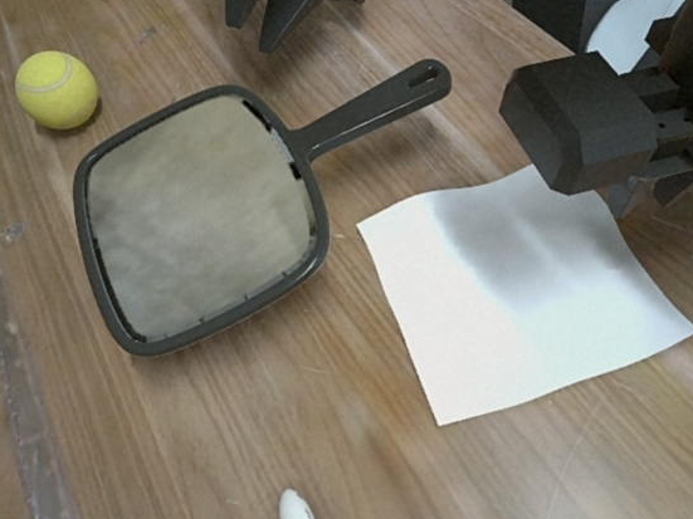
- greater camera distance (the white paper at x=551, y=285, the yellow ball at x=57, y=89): the yellow ball
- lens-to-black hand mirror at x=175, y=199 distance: 0.377 m
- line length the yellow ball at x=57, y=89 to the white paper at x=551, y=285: 0.412 m
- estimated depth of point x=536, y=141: 0.253 m
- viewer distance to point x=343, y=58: 0.498 m
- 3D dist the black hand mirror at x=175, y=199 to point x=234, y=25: 0.124 m
